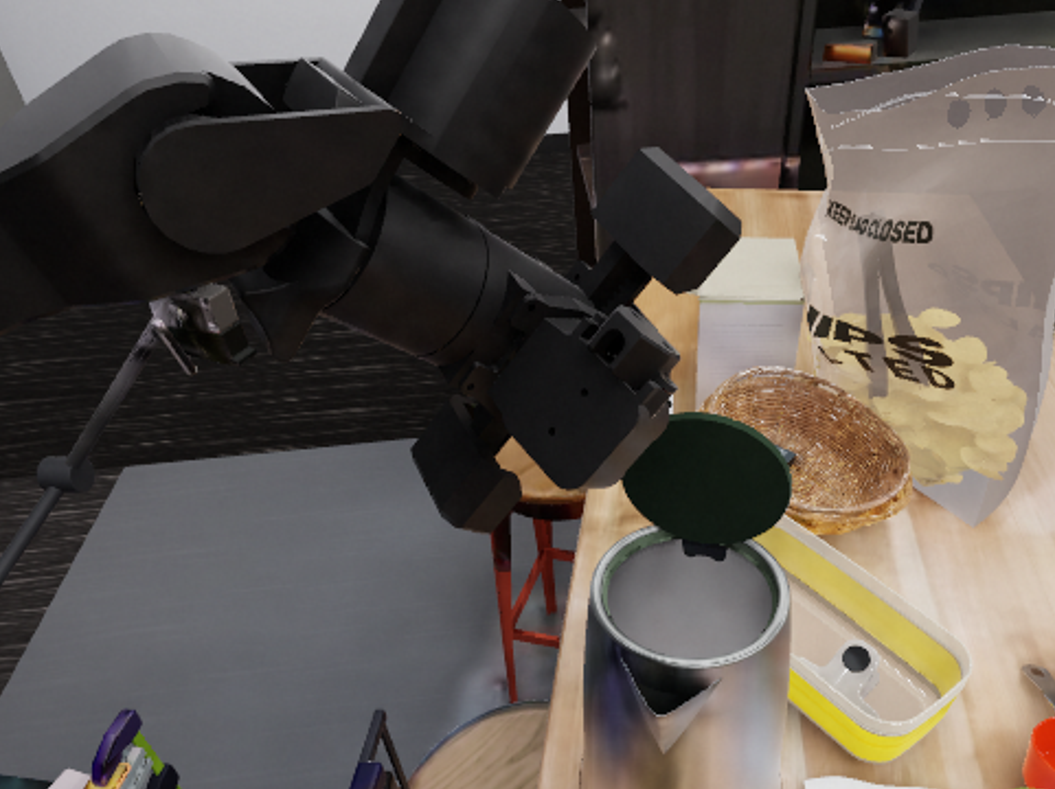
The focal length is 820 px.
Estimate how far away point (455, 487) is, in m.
0.38
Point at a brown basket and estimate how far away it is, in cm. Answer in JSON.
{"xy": [834, 428], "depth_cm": 87.0}
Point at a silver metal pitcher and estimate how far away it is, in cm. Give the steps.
Location: (685, 746)
Endpoints: (585, 641), (791, 648)
Span in pixels = sqrt((791 - 585)^2 + (648 - 641)^2) = 206 px
Real span: about 12.1 cm
Depth = focal length * real span / span in pixels = 820 * 12.1 / 206 = 48.2 cm
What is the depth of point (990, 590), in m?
0.76
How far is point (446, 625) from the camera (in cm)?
202.2
